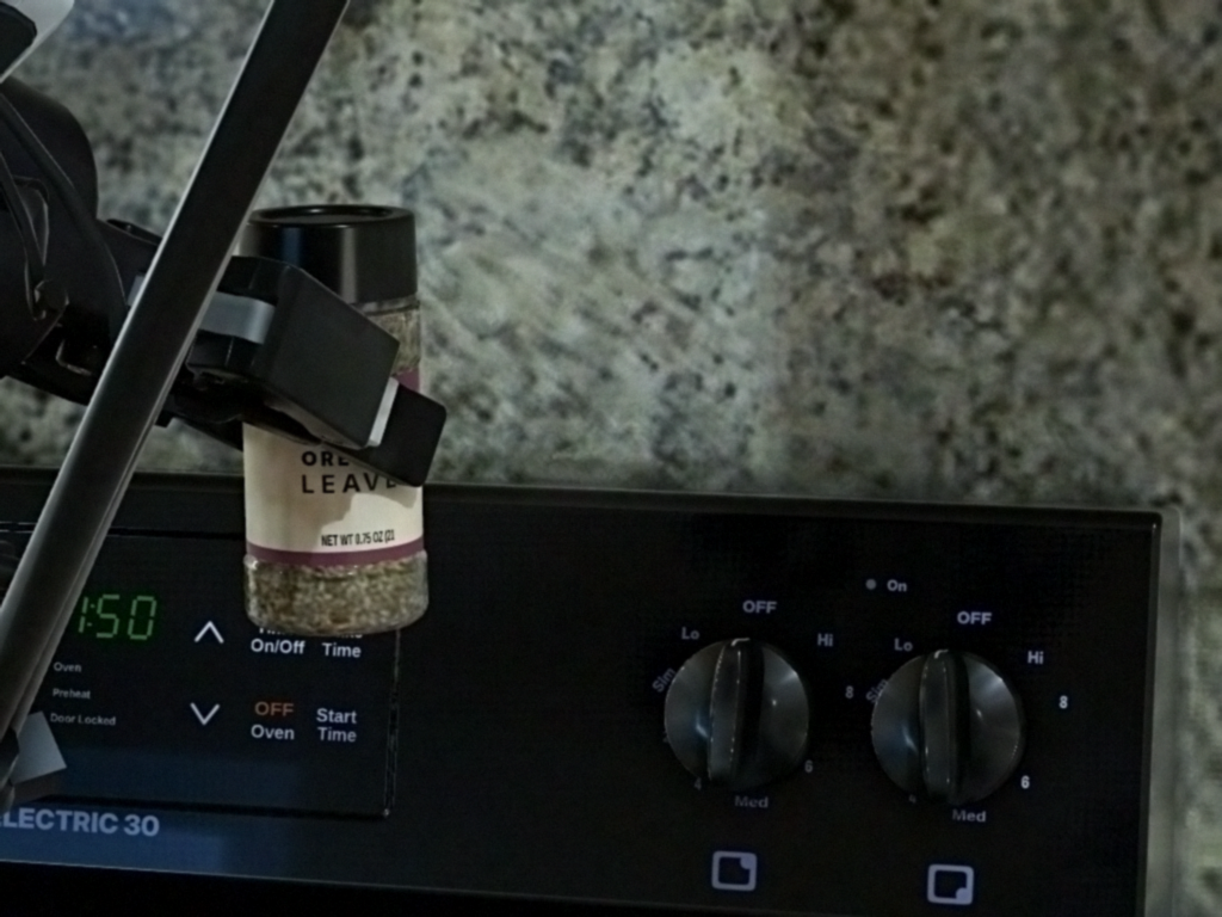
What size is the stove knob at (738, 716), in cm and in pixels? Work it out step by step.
Physical size ≈ 5.1 cm
Endpoints: (687, 768), (795, 660)
Size in pixels = √((795 - 687)² + (768 - 660)²) = 153 px
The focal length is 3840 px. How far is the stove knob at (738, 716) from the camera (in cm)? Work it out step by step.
Distance = focal length · physical size / size in pixels = 3840 · 5.1 / 153 = 128.0 cm
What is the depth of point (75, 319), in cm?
84.9
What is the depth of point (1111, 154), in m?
1.32
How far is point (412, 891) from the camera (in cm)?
132.0
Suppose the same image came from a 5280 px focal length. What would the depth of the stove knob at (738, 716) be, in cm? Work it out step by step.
Distance = focal length · physical size / size in pixels = 5280 · 5.1 / 153 = 176.0 cm
